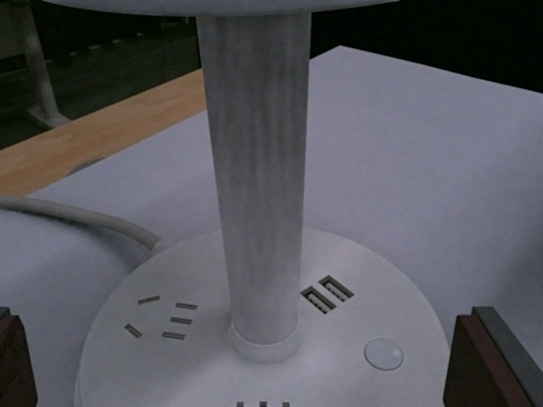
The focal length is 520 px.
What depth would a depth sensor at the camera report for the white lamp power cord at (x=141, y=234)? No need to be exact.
9 inches
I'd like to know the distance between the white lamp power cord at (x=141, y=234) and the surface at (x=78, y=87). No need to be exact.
72 inches
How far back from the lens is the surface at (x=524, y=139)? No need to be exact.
13 inches
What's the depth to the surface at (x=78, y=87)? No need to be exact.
73 inches
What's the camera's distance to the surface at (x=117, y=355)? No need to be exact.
6 inches
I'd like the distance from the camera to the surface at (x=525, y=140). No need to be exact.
13 inches
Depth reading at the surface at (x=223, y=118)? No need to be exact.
4 inches
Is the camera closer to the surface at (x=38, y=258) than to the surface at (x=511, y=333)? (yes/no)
no
